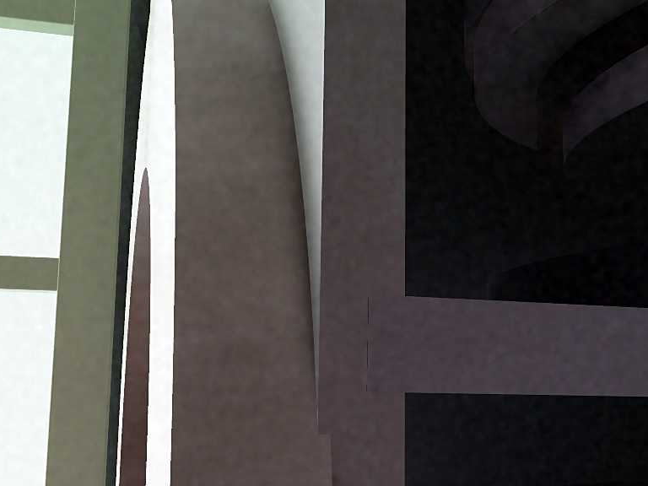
what is distance of pixel <268, 337> to the camera
Answer in centimeters. Leave out the unit.
15.4
what is distance of pixel <347, 150> to the camera
Answer in centimeters. Leave out the unit.
15.9
what is distance of pixel <170, 64> to the camera
Answer in centimeters. Leave out the unit.
20.2
what is distance of pixel <548, 355> to the camera
Answer in centimeters. Leave out the unit.
16.3
what is distance of pixel <489, 57> to the camera
Answer in centimeters. Leave out the unit.
36.9
what is distance of pixel <240, 271> to the camera
Answer in centimeters. Leave out the unit.
15.9
how far is pixel <240, 271> from pixel <489, 57> in real life
Answer in centimeters. Leave out the unit.
24.4
How far off is pixel <222, 478> from whoever took this picture? Answer in centimeters. Leave out the unit.
14.3
